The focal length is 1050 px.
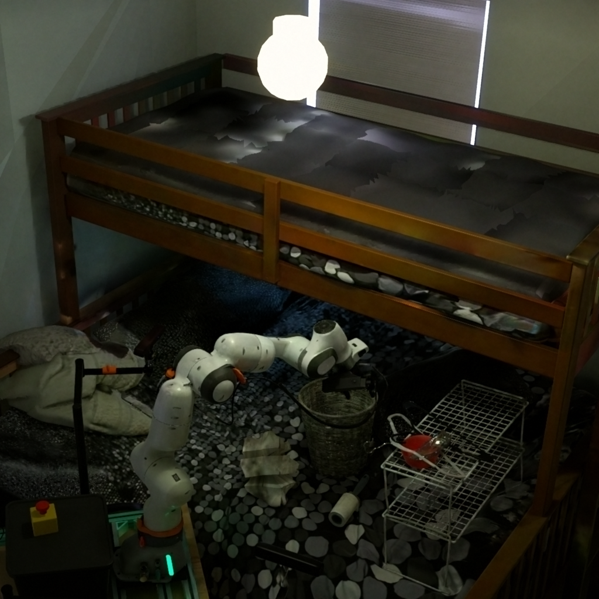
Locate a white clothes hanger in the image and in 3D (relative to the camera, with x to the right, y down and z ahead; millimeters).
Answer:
(403, 448), at (311, 447, 3161)

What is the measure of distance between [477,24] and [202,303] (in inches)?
64.21

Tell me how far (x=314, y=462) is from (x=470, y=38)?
167.6 centimetres

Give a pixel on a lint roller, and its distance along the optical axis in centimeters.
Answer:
[341, 508], 342.7 centimeters

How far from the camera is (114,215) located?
3.874 m

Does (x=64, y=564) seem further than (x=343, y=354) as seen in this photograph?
No

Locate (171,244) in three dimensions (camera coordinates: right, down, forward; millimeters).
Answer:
(-459, -196, 3771)

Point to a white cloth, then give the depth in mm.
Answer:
(269, 477), 3569 mm

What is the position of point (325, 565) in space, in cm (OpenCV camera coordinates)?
(8.2, 83.6, 330.5)

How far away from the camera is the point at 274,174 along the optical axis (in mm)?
3709

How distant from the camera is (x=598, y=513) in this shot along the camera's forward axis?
409.8 centimetres

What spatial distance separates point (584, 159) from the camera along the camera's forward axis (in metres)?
3.924

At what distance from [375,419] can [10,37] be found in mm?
1914

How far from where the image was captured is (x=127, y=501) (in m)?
3.635

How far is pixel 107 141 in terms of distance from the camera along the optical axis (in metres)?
3.737

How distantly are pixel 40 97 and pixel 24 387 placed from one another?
109.9cm

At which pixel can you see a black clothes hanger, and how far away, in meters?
(482,457), 3.173 meters

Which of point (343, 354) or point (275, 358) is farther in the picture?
point (275, 358)

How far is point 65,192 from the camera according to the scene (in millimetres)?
4000

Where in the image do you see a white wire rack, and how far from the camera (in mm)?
[392, 504], 3317 mm

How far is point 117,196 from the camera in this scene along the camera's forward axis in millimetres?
3842

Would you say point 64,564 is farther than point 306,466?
No
